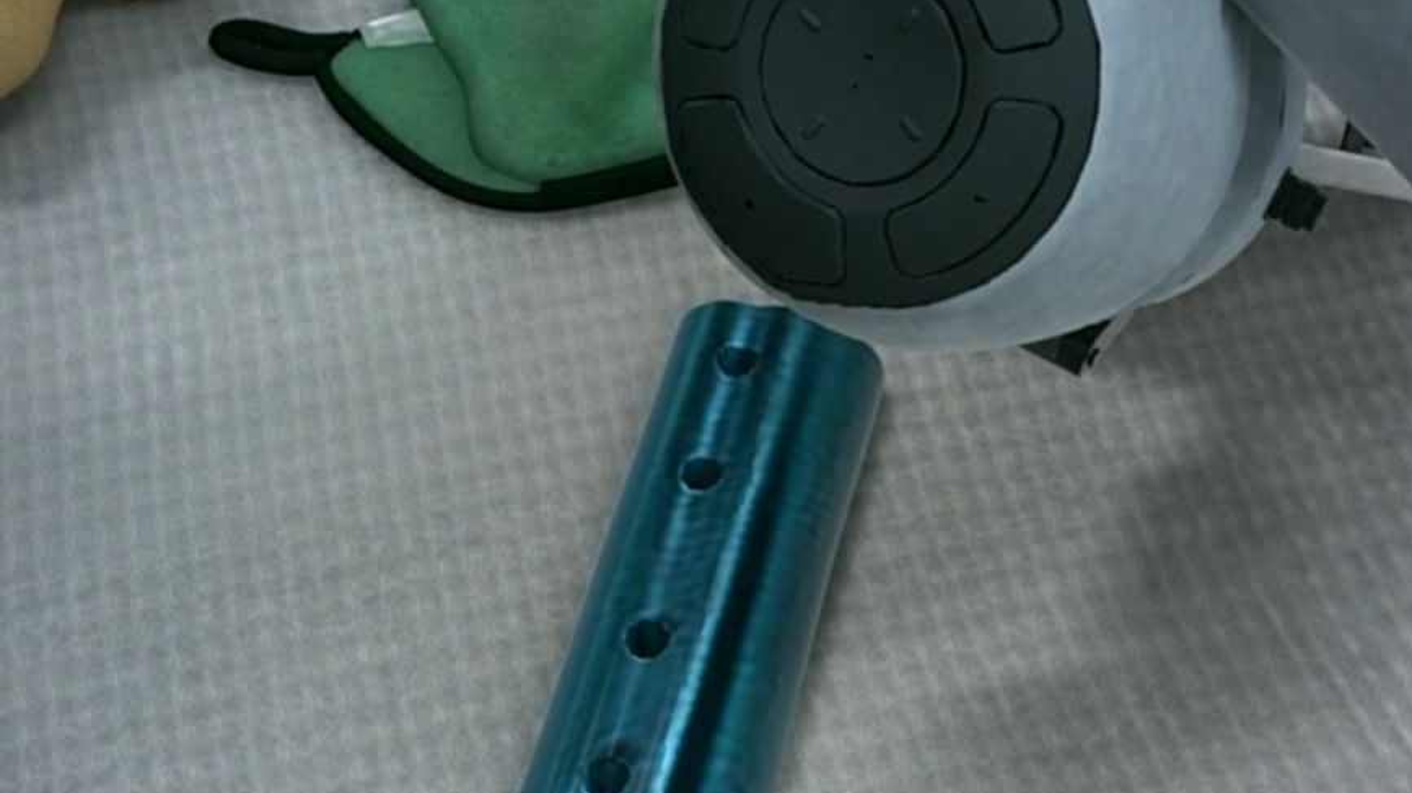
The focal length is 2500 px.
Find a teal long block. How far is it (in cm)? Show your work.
Pixel: (670, 692)
Edges: (594, 563), (815, 628)
Apparent size = √((815 − 594)² + (628 − 563)²) = 230 px
Physical size ≈ 5.9 cm
Depth = focal length × physical size / apparent size = 2500 × 5.9 / 230 = 64.1 cm
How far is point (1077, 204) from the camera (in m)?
0.353
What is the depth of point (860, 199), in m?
0.360
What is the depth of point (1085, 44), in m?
0.344
